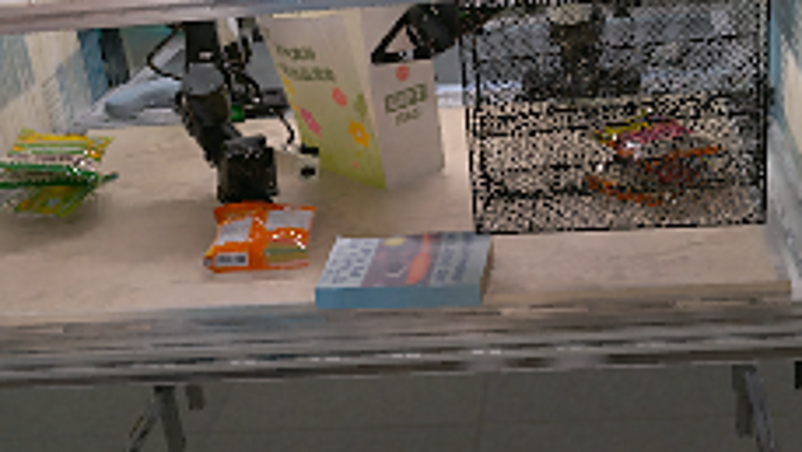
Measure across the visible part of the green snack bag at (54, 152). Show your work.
Real span ≈ 12.4 cm
Edge pixels: (10, 149), (100, 157)
Span in the image = √((100 - 10)² + (157 - 149)²) = 90 px
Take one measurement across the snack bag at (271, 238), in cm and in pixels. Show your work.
Real span ≈ 12.2 cm
Edge pixels: (218, 238), (308, 238)
Span in the image = 308 - 218 = 90 px
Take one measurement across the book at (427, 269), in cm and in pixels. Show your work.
Real span ≈ 20.1 cm
Edge pixels: (326, 269), (493, 269)
Span in the image = 493 - 326 = 167 px
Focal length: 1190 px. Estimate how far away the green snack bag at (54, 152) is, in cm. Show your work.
Distance from the camera = focal length · real span / span in the image = 1190 · 12.4 / 90 = 164.0 cm
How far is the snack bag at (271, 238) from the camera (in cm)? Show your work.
Distance from the camera = focal length · real span / span in the image = 1190 · 12.2 / 90 = 161.3 cm
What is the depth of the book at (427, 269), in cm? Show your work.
Distance from the camera = focal length · real span / span in the image = 1190 · 20.1 / 167 = 143.2 cm
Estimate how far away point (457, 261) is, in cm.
140.3
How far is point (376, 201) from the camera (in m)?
1.666
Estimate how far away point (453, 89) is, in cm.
210.6
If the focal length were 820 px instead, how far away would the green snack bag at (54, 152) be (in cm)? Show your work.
Distance from the camera = focal length · real span / span in the image = 820 · 12.4 / 90 = 113.0 cm
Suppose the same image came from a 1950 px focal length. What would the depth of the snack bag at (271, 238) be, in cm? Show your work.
Distance from the camera = focal length · real span / span in the image = 1950 · 12.2 / 90 = 264.3 cm
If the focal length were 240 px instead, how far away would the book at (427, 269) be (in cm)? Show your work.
Distance from the camera = focal length · real span / span in the image = 240 · 20.1 / 167 = 28.9 cm
